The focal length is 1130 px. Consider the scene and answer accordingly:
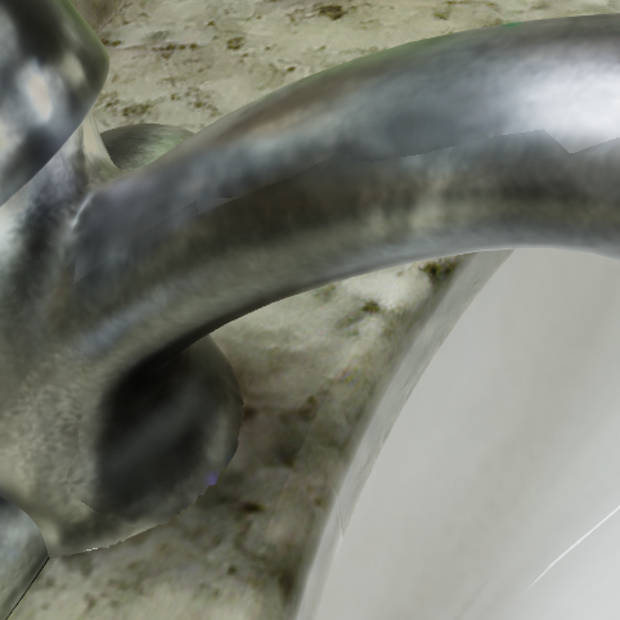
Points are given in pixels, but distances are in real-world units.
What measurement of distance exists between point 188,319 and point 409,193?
3.9 cm

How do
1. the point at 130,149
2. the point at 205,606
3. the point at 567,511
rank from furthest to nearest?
the point at 567,511 > the point at 130,149 > the point at 205,606

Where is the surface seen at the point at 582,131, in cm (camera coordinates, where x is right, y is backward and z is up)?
(2.7, -11.2, 1.8)

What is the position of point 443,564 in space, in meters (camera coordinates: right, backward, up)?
(0.036, -0.315, -0.069)

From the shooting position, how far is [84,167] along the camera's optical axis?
158 millimetres

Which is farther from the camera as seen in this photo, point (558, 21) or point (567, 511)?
point (567, 511)

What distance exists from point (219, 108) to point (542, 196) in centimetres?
16.4

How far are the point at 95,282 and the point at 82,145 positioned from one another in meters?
0.02

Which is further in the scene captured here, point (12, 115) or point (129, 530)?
point (129, 530)

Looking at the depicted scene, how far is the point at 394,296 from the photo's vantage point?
0.21m

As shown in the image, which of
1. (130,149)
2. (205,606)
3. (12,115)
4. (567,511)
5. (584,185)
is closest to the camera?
(584,185)

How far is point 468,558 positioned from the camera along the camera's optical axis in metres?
0.32

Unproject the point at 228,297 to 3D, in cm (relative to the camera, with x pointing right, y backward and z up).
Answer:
(-1.0, -14.0, 0.2)

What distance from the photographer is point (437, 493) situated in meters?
0.29

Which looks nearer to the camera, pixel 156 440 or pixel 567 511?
pixel 156 440

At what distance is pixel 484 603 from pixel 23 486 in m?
0.19

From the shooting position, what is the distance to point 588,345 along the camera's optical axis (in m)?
0.32

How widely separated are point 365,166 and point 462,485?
195 mm

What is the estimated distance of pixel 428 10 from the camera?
29.4 centimetres

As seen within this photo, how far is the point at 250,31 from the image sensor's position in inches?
11.61

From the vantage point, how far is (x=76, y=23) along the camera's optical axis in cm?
15.1

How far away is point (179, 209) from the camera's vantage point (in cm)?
13.9
